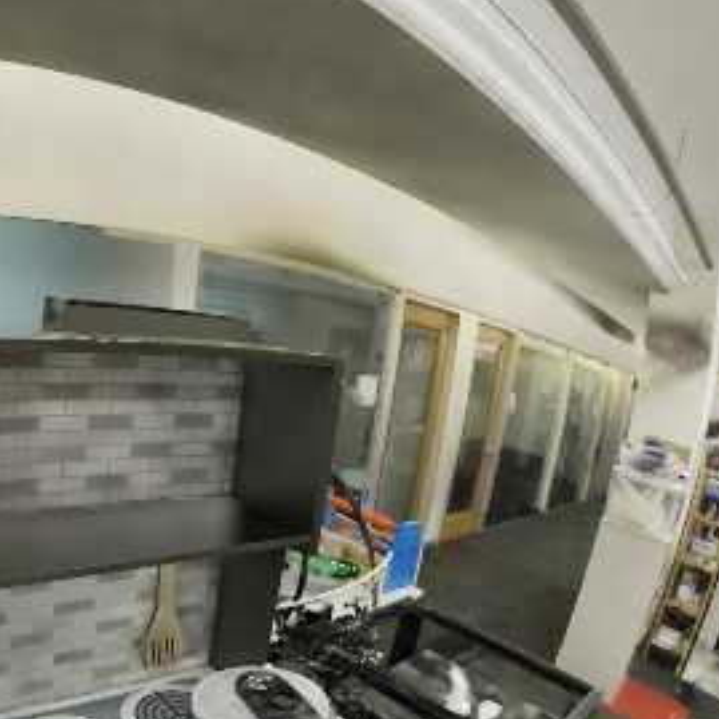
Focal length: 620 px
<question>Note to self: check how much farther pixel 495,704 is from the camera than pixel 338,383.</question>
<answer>Taking pixel 338,383 as the reference, pixel 495,704 is farther away by 26 centimeters.</answer>
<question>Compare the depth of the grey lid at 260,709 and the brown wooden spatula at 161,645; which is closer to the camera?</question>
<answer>Of the grey lid at 260,709 and the brown wooden spatula at 161,645, the one in front from the camera's view is the grey lid.</answer>
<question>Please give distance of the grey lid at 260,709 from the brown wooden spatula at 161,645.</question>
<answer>distance from the grey lid at 260,709 to the brown wooden spatula at 161,645 is roughly 17 centimeters</answer>
